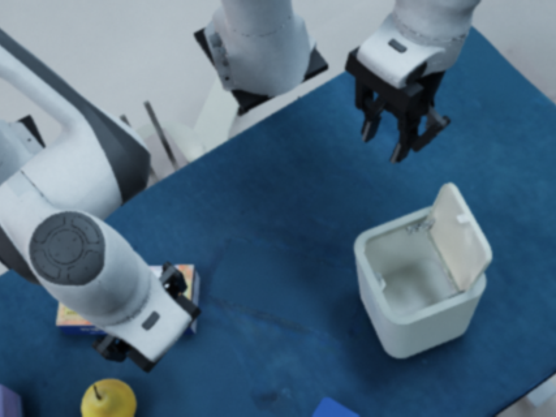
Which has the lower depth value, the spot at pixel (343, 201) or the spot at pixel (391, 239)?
spot at pixel (391, 239)
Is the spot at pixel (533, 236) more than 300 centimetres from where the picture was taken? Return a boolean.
false
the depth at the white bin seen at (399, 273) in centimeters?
113.7
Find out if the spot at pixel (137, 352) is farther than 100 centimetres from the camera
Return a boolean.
false
